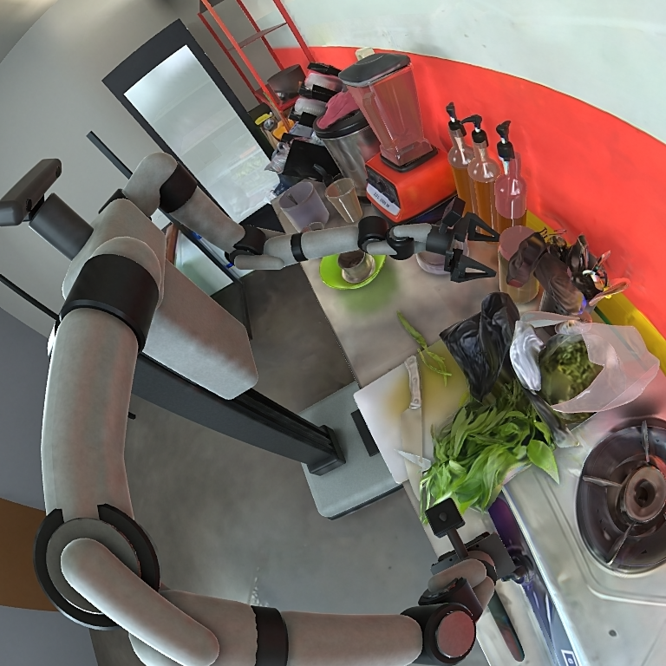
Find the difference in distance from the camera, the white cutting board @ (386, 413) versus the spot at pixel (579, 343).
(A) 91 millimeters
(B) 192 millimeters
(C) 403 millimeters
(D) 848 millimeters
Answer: (B)
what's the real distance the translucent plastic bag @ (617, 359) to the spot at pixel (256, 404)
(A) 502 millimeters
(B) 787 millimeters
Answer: (B)
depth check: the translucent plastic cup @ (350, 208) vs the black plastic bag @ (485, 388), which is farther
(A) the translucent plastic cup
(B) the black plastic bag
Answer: (A)
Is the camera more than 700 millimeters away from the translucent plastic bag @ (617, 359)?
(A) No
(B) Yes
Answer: (A)
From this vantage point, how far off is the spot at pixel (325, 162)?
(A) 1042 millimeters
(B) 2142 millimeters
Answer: (A)
